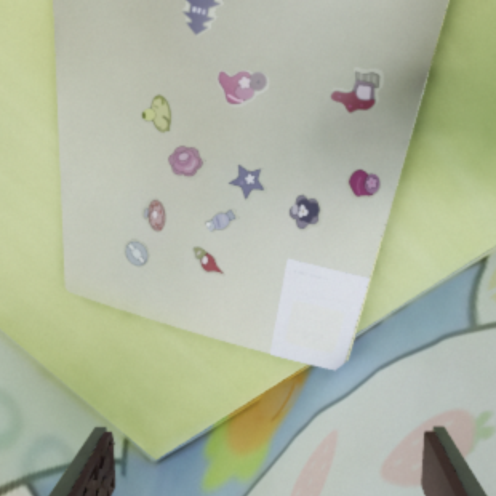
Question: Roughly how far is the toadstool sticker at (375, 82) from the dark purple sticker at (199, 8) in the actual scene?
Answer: roughly 12.0 centimeters

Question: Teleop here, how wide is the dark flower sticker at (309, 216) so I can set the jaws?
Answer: roughly 2.4 centimeters

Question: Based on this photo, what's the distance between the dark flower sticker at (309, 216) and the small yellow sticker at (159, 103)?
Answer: roughly 13.1 centimeters

